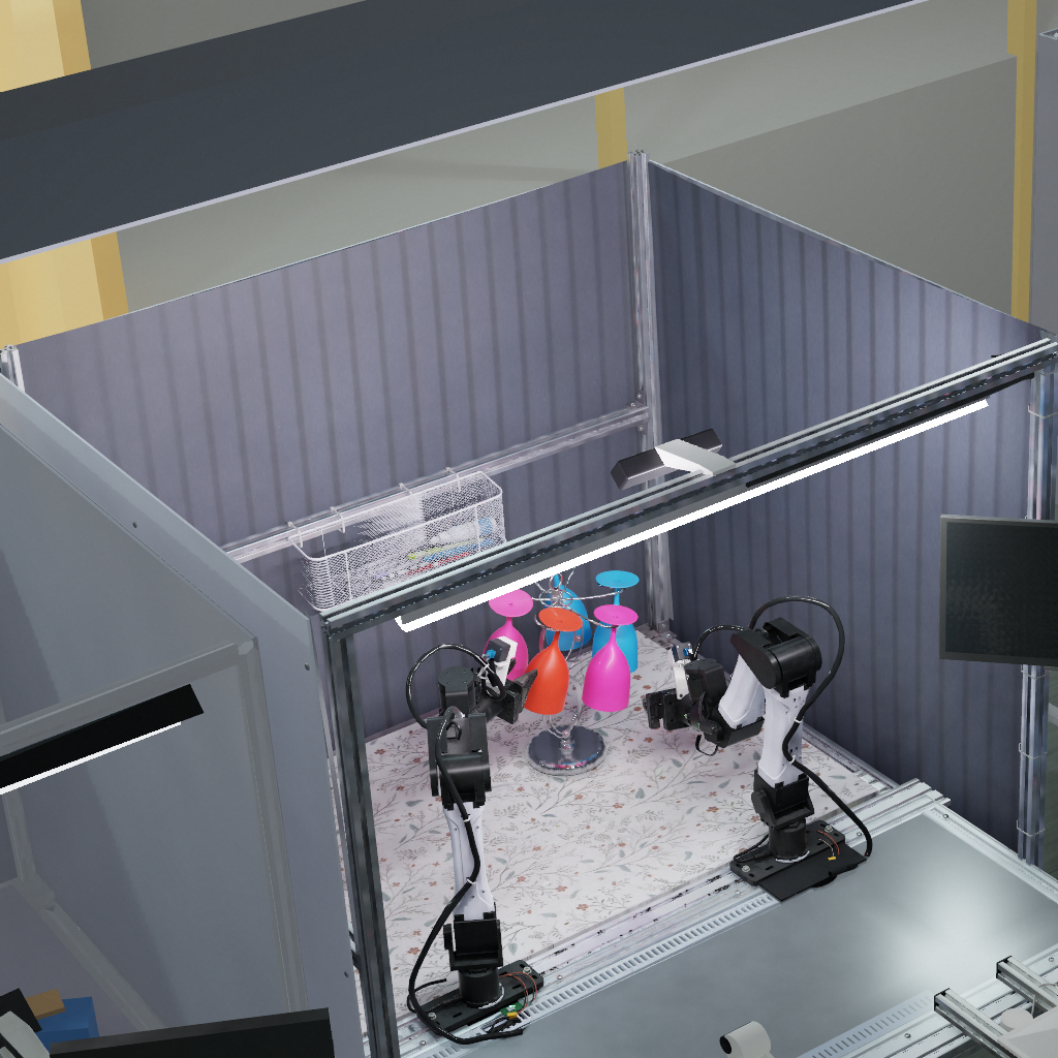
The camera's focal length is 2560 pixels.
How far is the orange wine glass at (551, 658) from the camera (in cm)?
437.8
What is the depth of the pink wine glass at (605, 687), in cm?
443.2
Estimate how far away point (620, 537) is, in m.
3.450
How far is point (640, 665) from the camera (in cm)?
482.2
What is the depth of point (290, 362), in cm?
430.2
